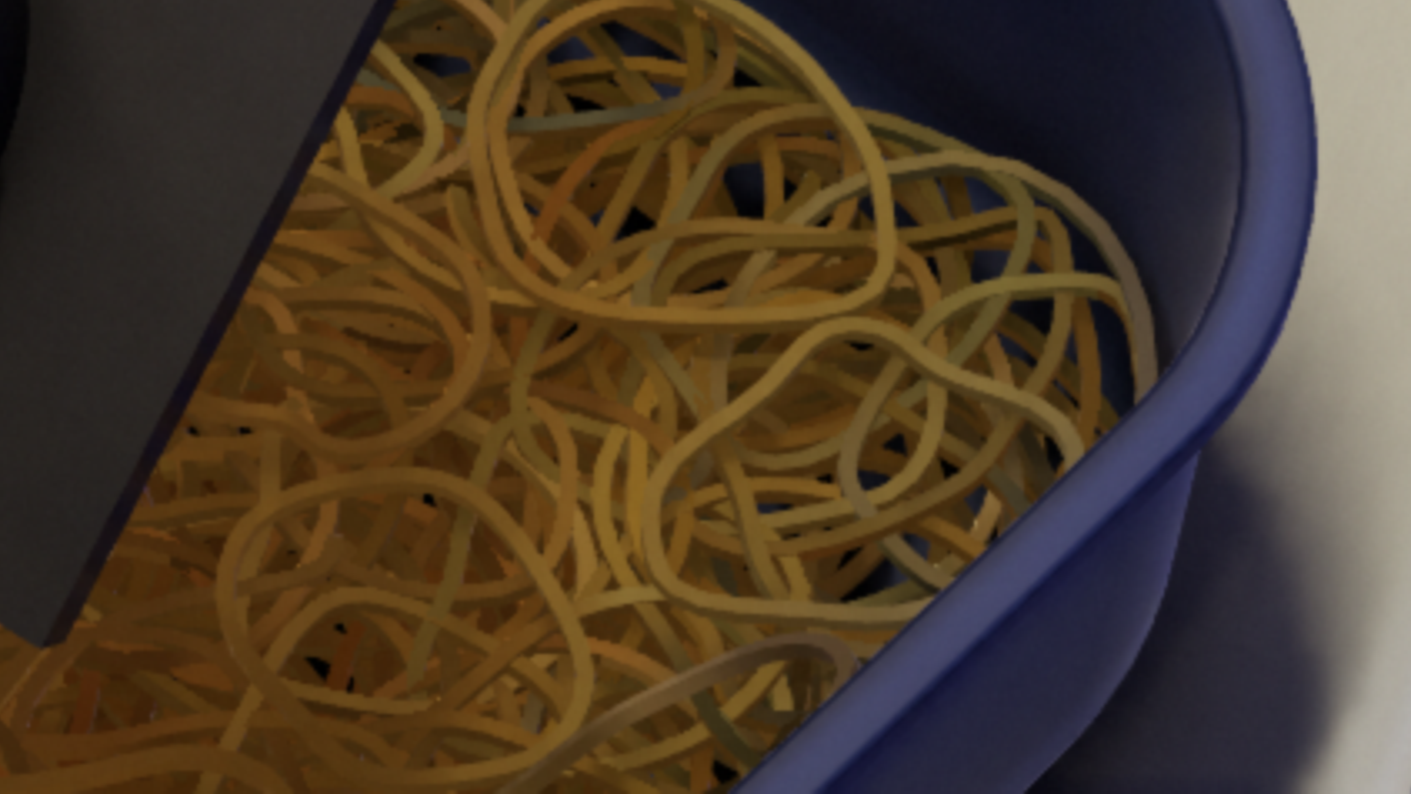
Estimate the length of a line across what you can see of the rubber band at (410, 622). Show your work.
Actual size ≈ 2.9 cm
Edges: (287, 720), (524, 533)
Apparent size = √((524 - 287)² + (720 - 533)²) = 302 px
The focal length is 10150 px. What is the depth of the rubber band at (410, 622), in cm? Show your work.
Depth = focal length · actual size / apparent size = 10150 · 2.9 / 302 = 97.5 cm
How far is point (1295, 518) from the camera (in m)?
0.982
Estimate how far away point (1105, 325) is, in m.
0.984
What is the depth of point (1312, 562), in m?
0.979
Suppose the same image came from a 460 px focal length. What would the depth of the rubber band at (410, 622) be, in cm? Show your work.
Depth = focal length · actual size / apparent size = 460 · 2.9 / 302 = 4.4 cm
